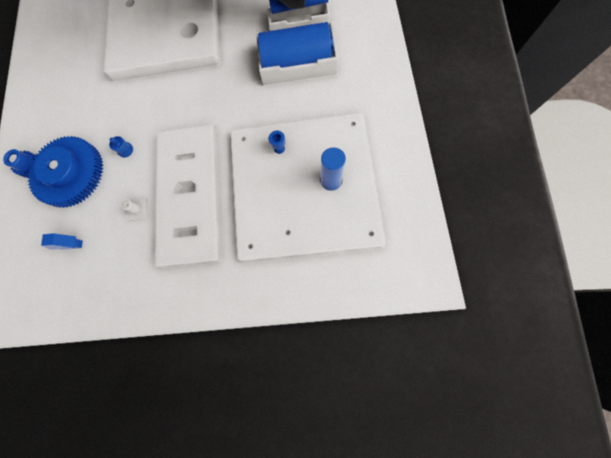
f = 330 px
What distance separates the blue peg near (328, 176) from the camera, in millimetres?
227 mm
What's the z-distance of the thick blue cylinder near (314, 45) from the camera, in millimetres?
257 mm
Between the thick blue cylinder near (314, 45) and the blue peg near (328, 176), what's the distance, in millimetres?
115 mm
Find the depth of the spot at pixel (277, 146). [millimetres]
245 mm
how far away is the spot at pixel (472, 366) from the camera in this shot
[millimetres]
240 mm
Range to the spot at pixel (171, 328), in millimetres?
244 mm
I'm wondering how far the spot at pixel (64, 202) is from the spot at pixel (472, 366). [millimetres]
336 mm
